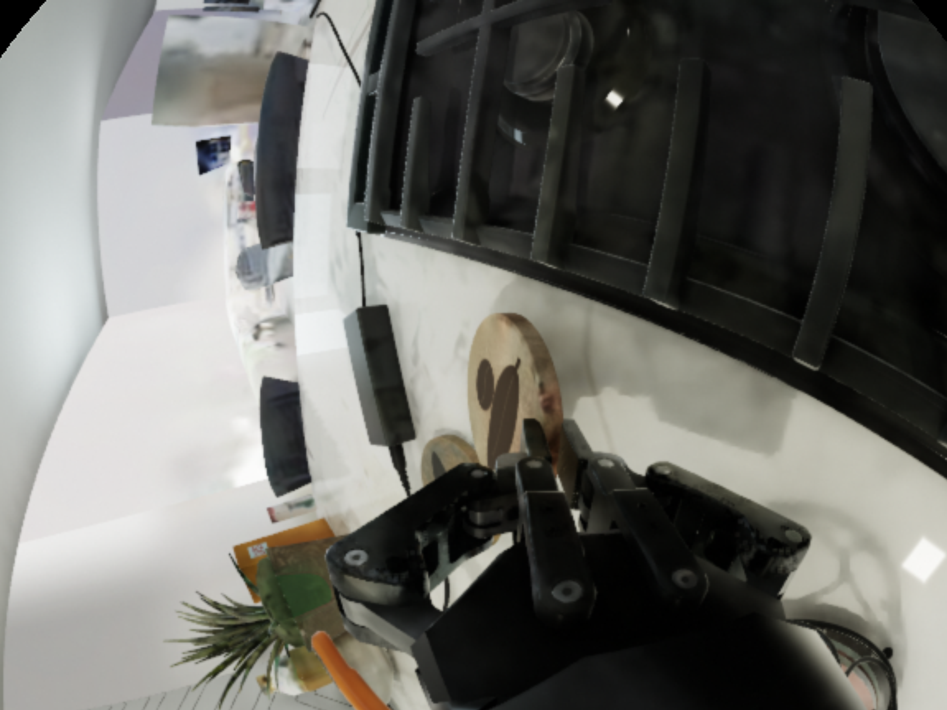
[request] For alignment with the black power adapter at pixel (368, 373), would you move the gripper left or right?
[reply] left
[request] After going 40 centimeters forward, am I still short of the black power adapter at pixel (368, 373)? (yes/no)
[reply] no
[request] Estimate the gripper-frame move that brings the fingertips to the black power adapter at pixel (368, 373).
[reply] 12.4 centimeters left; 2.1 centimeters down; 17.5 centimeters forward
